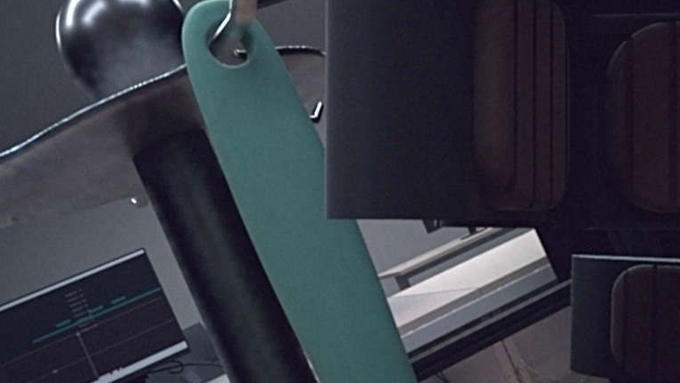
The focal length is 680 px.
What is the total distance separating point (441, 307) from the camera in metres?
1.578

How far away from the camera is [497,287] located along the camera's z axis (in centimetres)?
162.3

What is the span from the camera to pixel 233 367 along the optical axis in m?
0.148

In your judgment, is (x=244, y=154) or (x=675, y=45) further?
(x=244, y=154)

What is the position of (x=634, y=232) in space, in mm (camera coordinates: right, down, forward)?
(558, 78, 1307)

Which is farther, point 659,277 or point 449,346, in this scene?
point 449,346

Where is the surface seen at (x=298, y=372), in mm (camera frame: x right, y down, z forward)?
(-9, 40, 149)

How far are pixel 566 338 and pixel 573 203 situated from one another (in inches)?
66.95

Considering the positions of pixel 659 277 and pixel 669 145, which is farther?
pixel 659 277

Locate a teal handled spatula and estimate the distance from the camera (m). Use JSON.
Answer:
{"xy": [284, 222], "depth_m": 0.106}

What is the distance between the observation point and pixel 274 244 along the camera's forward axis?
10.6cm

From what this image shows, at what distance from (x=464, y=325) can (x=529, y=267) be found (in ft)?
0.721

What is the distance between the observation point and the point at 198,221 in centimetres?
14.9

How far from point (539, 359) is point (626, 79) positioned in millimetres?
1670

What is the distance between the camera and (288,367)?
0.486 feet

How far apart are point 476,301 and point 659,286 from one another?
1.524 m

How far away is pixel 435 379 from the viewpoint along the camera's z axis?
1549 mm

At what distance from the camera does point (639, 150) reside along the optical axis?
63 millimetres
